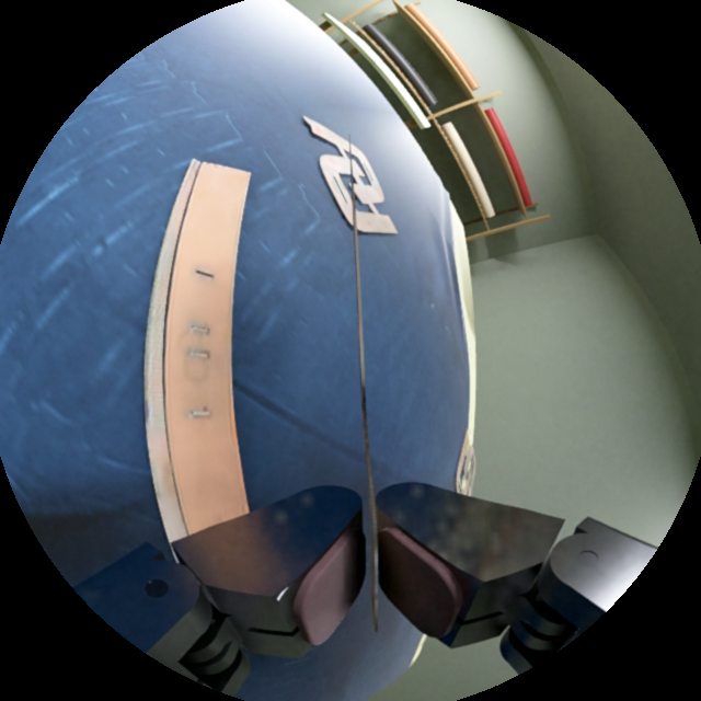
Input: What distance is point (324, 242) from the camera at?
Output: Roughly 16.2 centimeters
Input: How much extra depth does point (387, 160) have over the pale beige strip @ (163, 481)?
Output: Roughly 24.3 centimeters
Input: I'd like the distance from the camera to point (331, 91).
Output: Roughly 22.5 centimeters
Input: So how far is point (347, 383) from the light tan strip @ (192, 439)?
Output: Roughly 9.9 centimeters
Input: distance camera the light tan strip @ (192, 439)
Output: Roughly 7.8 centimeters
